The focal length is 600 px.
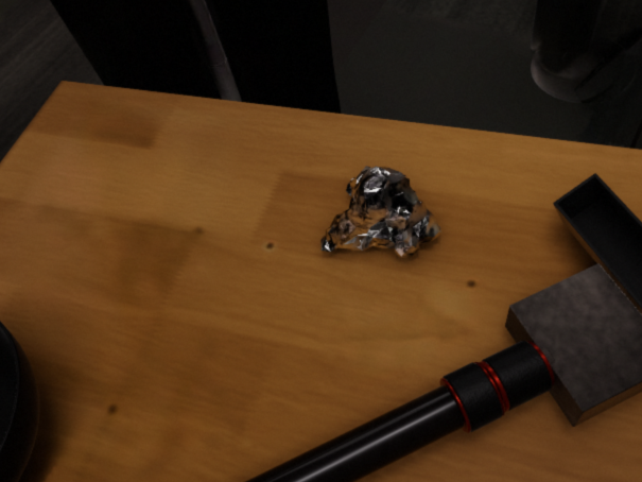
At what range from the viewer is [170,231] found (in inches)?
19.84

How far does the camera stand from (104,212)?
52.8 centimetres

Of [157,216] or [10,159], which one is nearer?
[157,216]

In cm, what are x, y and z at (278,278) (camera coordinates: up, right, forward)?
(-2.9, -3.2, 46.1)

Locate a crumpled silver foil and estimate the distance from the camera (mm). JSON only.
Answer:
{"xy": [361, 219], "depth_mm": 434}

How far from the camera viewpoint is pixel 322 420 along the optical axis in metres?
0.396

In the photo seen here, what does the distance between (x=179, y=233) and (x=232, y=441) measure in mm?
182

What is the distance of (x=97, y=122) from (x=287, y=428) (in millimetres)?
365

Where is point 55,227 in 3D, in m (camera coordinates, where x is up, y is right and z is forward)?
(0.011, -0.227, 0.528)

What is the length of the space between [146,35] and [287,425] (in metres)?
0.581

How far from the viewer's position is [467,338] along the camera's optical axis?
409 mm

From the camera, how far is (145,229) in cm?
51.0

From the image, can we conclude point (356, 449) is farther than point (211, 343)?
No

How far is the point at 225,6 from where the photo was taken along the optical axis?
0.738m

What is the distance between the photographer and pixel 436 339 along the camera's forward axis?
413 millimetres

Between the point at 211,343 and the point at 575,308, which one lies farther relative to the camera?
the point at 211,343

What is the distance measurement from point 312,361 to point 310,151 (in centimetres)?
19.5

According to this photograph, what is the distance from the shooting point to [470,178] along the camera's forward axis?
0.483m
